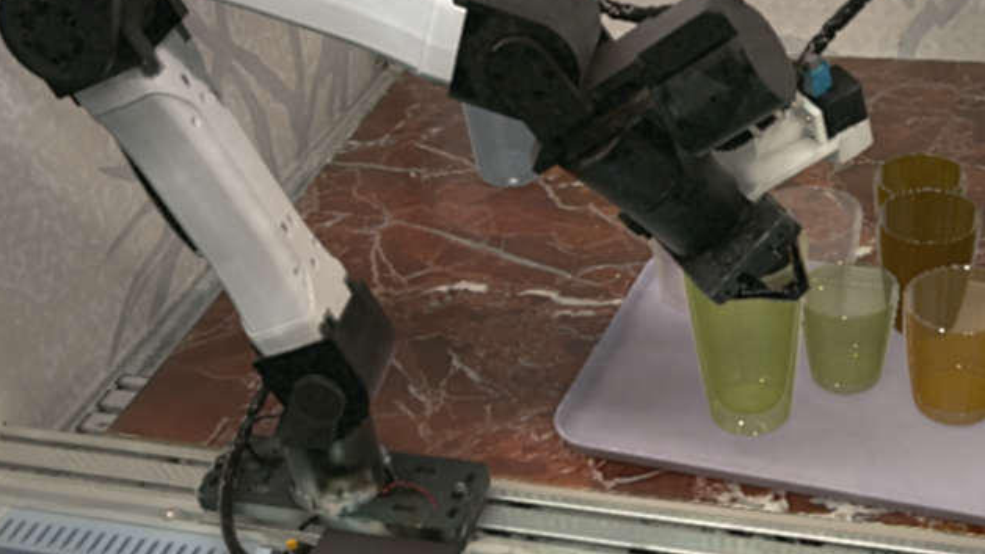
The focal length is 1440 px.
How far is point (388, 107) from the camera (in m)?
1.513
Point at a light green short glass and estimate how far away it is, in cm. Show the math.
Location: (860, 341)
Edges: (837, 393), (856, 262)
Apparent span = sqrt((856 - 837)**2 + (393 - 262)**2) = 132 px
Real span ~ 9.9 cm
Depth = focal length * real span / apparent span = 1440 * 9.9 / 132 = 108.0 cm
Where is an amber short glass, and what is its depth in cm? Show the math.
Location: (938, 305)
Edges: (964, 265), (964, 424)
Apparent span = 424 - 265 = 159 px
Real span ~ 11.4 cm
Depth = focal length * real span / apparent span = 1440 * 11.4 / 159 = 103.2 cm
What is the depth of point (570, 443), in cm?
104.6
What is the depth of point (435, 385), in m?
1.135
